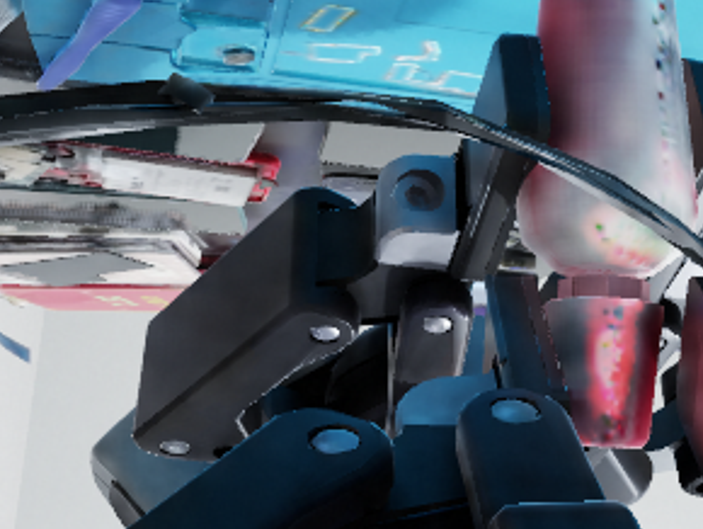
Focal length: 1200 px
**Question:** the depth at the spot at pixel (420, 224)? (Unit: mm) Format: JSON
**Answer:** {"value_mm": 187}

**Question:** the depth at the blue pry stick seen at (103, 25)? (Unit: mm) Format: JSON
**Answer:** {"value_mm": 384}

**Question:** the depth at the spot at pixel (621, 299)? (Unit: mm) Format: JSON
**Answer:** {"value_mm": 165}

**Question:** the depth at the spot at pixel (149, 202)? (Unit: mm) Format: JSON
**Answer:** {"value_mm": 651}

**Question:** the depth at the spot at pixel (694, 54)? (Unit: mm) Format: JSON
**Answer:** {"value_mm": 416}

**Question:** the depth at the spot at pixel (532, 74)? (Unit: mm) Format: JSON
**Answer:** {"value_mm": 171}

